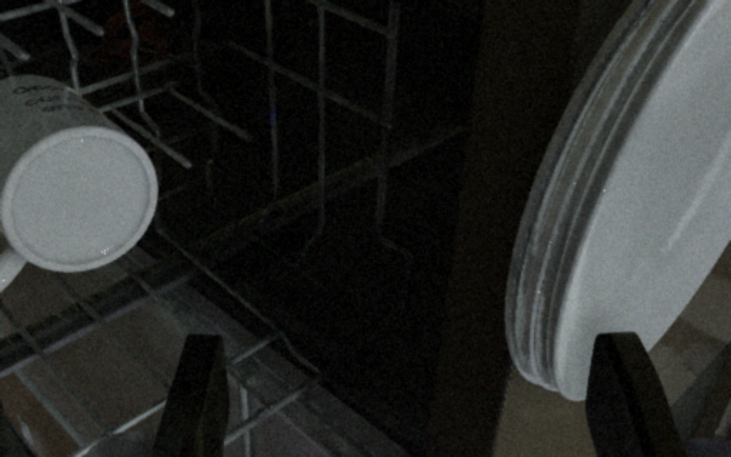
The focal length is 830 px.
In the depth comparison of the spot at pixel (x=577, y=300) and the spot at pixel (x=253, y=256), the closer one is the spot at pixel (x=577, y=300).
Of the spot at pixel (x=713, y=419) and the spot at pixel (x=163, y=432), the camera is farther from the spot at pixel (x=713, y=419).
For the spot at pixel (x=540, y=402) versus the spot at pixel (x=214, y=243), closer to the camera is the spot at pixel (x=540, y=402).
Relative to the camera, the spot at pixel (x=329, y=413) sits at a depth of 564 mm.
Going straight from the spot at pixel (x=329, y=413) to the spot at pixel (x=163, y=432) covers 435 mm.
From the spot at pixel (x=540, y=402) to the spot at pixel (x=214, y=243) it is 293 mm.
